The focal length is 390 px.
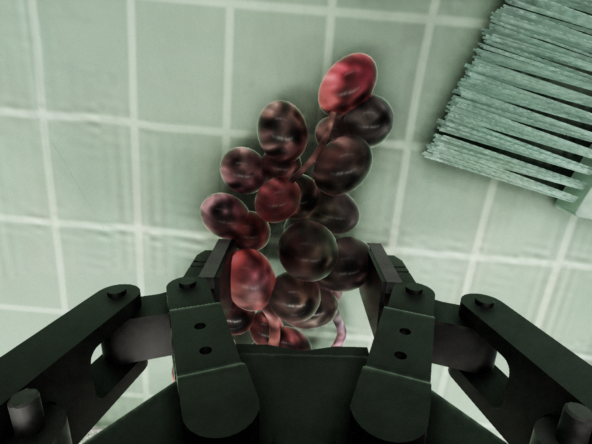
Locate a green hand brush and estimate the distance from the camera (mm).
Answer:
[481,80], 146 mm

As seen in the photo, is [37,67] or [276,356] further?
[37,67]

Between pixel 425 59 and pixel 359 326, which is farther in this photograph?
pixel 359 326

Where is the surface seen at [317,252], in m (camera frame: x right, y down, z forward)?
(0.007, 0.010, 0.131)

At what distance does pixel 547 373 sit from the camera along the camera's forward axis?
0.269 ft

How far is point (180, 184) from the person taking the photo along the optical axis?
0.172 m

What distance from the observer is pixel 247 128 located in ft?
0.536

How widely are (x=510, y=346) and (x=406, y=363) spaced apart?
0.033 meters

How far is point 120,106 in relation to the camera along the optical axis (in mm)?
162

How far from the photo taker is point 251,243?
15.3 centimetres

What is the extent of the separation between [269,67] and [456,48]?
0.074 metres

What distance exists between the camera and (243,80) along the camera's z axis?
0.157 m

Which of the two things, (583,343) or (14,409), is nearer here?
(14,409)

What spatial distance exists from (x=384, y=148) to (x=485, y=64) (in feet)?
0.156

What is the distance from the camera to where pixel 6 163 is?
17.0cm

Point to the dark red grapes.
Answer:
(360, 129)

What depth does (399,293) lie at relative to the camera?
0.370 feet

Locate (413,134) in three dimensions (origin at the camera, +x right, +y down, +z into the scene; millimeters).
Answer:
(49, -36, 163)

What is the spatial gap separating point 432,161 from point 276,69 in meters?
0.076
